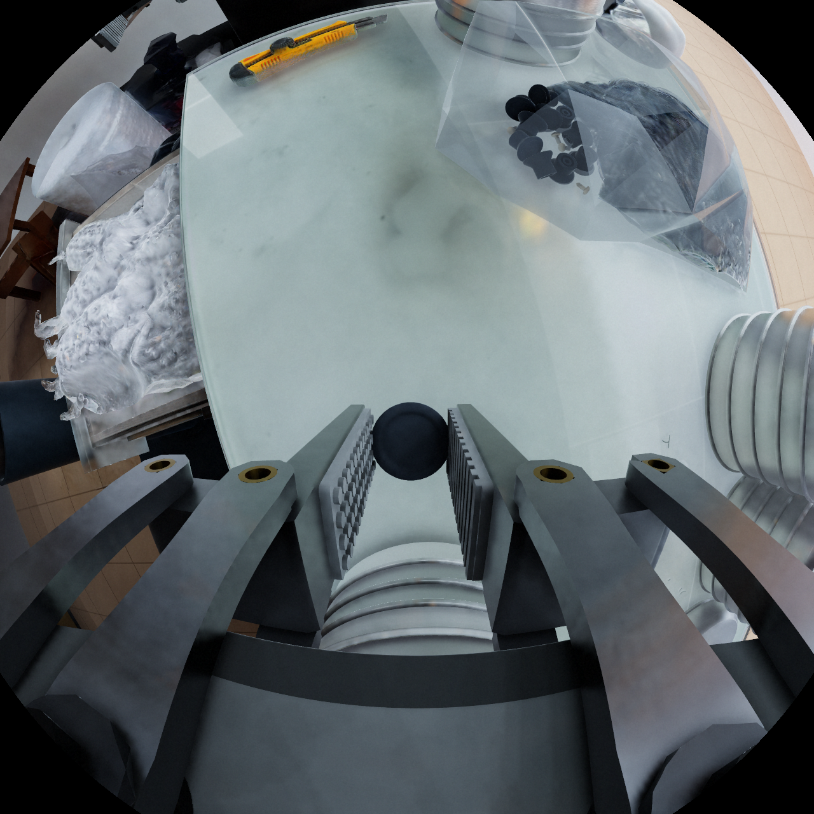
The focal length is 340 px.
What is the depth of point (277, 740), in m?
0.01
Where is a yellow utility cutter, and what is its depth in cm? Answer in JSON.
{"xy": [301, 51], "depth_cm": 17.2}
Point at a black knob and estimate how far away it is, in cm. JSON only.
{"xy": [396, 448], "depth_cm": 10.3}
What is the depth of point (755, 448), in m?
0.15
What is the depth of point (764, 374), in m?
0.14
